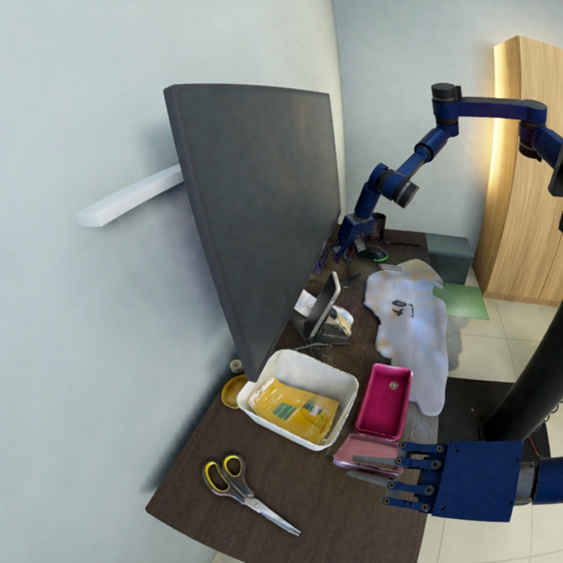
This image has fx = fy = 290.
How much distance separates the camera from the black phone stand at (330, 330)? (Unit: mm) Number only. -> 697
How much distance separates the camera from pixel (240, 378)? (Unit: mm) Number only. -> 617
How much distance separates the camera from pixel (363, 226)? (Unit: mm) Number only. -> 747
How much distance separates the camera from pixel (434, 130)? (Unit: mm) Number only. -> 643
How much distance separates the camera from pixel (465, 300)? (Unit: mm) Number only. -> 1828
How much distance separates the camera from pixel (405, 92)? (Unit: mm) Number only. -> 1664
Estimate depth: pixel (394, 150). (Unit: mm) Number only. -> 1948
